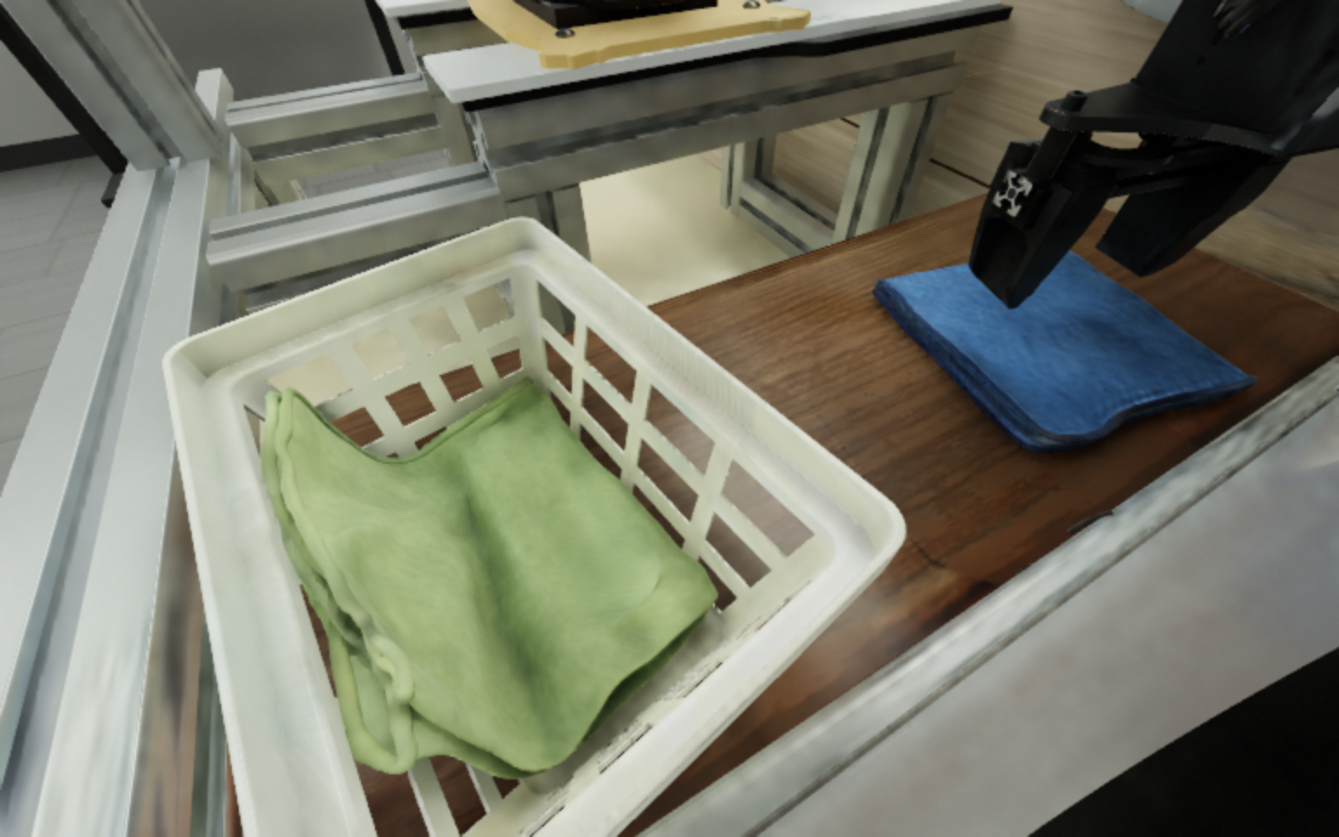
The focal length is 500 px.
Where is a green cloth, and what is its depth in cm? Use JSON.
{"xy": [518, 623], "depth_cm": 12.9}
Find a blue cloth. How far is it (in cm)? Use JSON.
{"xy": [1060, 363], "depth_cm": 19.1}
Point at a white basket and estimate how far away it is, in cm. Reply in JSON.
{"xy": [267, 759], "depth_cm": 6.9}
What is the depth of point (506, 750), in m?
0.095
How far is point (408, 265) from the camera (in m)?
0.144
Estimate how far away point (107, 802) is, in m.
0.086
